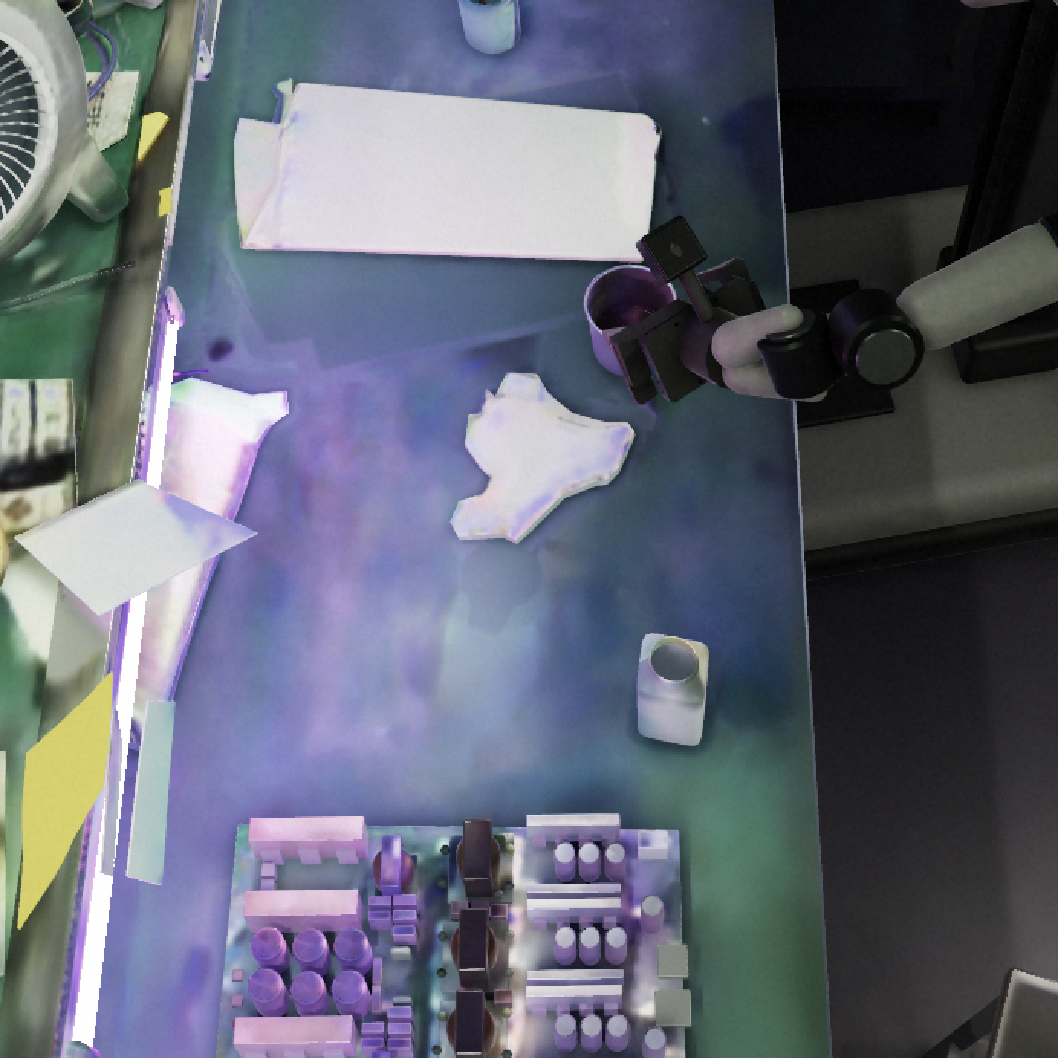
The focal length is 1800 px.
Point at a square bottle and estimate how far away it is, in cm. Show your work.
Pixel: (662, 710)
Edge pixels: (637, 686), (706, 693)
Apparent size = √((706 − 637)² + (693 − 686)²) = 69 px
True size ≈ 5.3 cm
Distance from the camera = focal length × true size / apparent size = 1800 × 5.3 / 69 = 138.3 cm
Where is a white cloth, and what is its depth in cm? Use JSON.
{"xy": [522, 464], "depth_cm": 155.6}
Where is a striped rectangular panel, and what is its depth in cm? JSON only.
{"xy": [20, 471], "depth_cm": 123.4}
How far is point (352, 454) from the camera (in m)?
1.581
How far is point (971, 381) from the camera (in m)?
2.232
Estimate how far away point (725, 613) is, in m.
1.510
